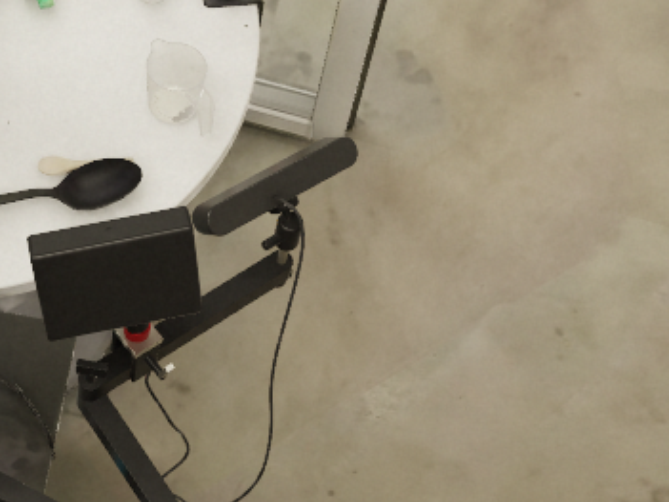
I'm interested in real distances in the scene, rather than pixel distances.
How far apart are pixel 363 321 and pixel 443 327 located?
0.470ft

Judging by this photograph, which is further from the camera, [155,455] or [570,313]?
[570,313]

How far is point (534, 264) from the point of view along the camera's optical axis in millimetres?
3150

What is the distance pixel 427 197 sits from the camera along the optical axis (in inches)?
125.76

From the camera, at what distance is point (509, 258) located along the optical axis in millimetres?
3149

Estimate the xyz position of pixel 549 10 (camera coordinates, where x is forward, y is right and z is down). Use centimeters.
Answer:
(347.9, 42.9, -48.1)

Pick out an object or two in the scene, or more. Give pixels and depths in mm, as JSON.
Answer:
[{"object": "black cooking spoon", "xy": [94, 182], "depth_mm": 2228}, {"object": "clear plastic measuring cup", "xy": [170, 60], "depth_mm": 2298}]

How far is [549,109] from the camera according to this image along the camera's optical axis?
10.974 ft

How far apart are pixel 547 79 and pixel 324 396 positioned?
33.46 inches

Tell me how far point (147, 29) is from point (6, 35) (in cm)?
19.7

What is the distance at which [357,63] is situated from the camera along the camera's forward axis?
3024 millimetres

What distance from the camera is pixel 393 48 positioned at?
11.057 feet

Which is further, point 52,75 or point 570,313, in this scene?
point 570,313

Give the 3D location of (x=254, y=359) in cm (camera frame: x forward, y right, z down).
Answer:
(295.9, -13.9, 18.9)

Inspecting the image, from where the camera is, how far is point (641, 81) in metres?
3.415

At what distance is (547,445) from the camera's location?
9.700 ft

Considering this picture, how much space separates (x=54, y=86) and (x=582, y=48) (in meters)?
1.435

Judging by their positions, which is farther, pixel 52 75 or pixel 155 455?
pixel 155 455
